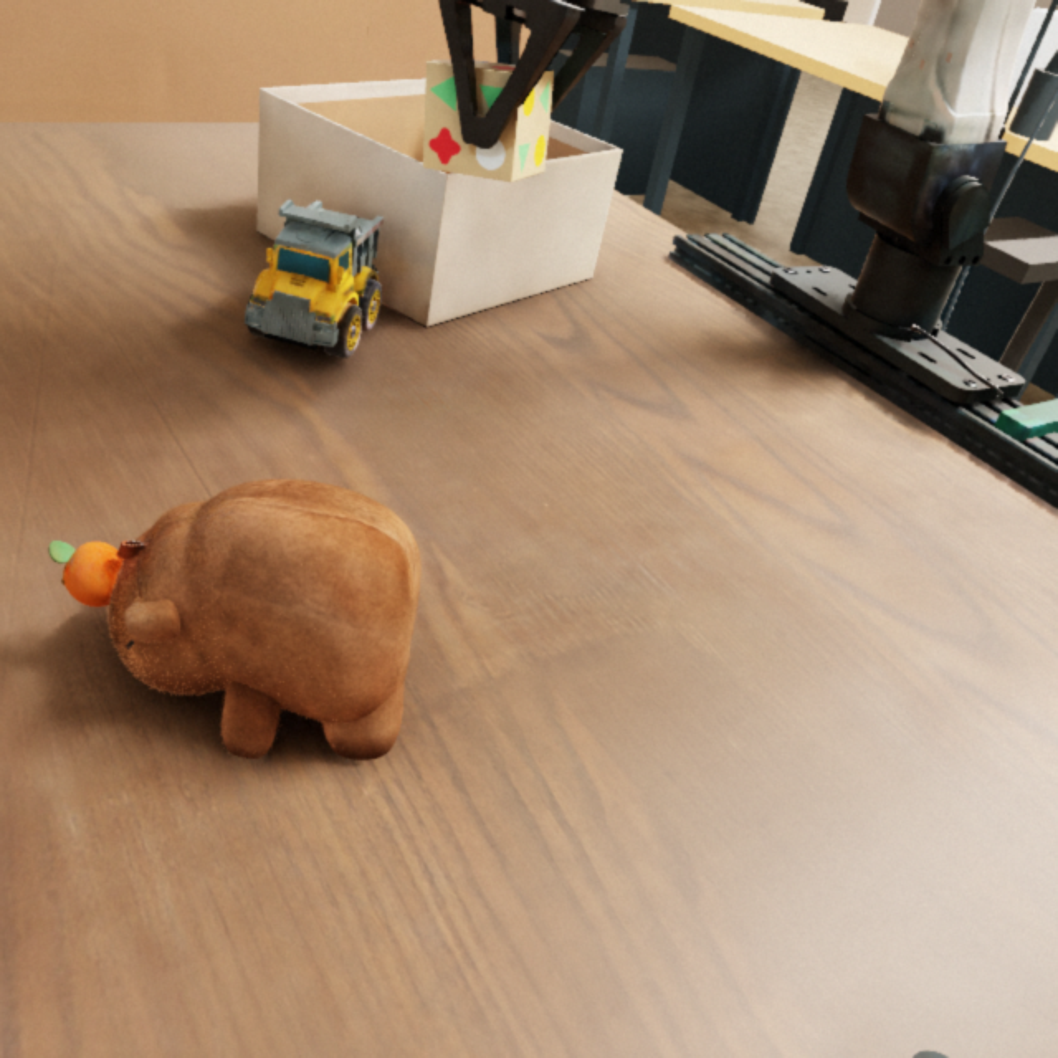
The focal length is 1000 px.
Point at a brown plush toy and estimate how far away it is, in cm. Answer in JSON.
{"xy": [333, 559], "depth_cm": 33.3}
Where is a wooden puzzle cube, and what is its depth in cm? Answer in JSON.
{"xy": [518, 138], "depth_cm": 48.3}
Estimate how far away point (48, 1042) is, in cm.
26.6
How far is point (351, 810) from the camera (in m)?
0.342
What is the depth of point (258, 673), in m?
0.339
